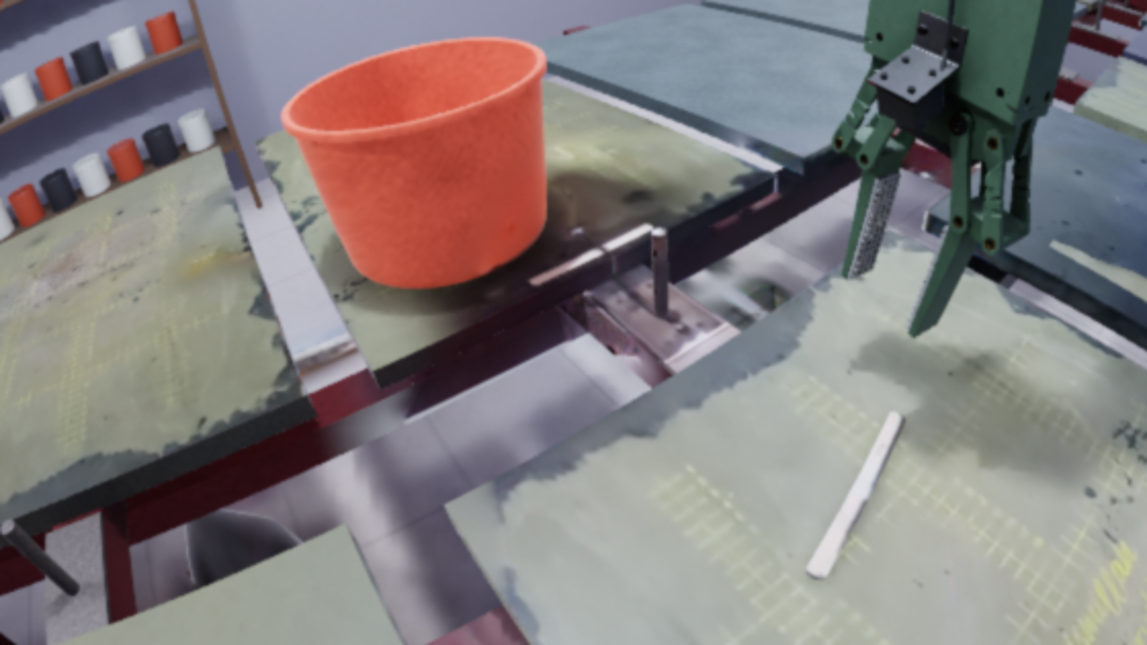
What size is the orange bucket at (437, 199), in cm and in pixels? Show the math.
Physical span ≈ 18.3 cm
Edges: (319, 193), (544, 137)
Span in pixels = √((544 − 319)² + (193 − 137)²) = 232 px
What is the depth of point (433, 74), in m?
0.61
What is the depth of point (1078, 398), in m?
0.29
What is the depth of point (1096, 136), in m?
0.56
